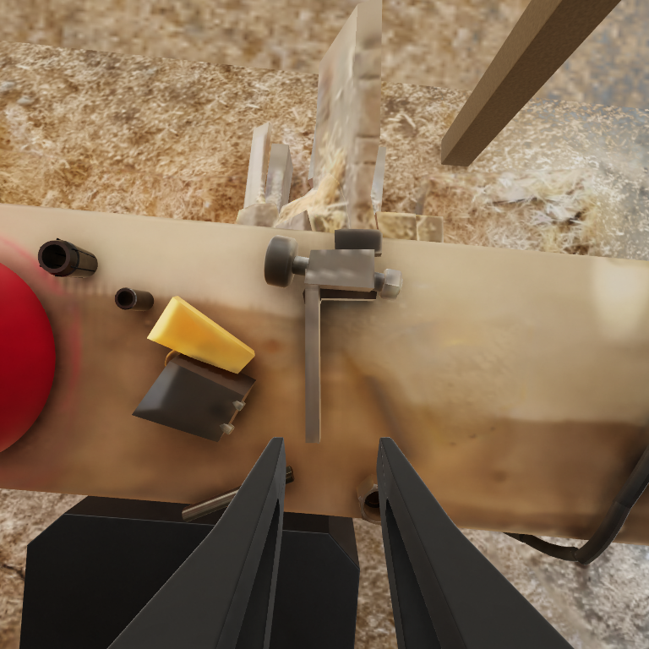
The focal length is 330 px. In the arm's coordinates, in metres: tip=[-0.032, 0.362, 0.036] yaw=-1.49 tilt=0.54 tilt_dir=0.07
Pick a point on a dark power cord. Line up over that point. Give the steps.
Dark power cord: pixel (583, 556)
Going straight down, the gripper lands at: (328, 401)
Gap right in the image ≈ 0.119 m
Gap up in the image ≈ -0.072 m
Image right, in the arm's axes = (cos(yaw), sin(yaw)) = (cos(-1.49), sin(-1.49)) = (0.081, -0.997)
Image up, in the arm's axes = (-sin(yaw), cos(yaw)) = (0.997, 0.081)
Move = gap right · image right + gap up · image up = 0.119 · (0.081, -0.997) + (-0.072) · (0.997, 0.081) = (-0.062, -0.124) m
Goal = tip + move = (-0.032, 0.362) + (-0.062, -0.124) = (-0.094, 0.238) m
Length of the move = √((-0.062)² + (-0.124)²) = 0.139 m
Lined up to begin with (within 0.02 m)? 0.139 ≥ 0.02, so no
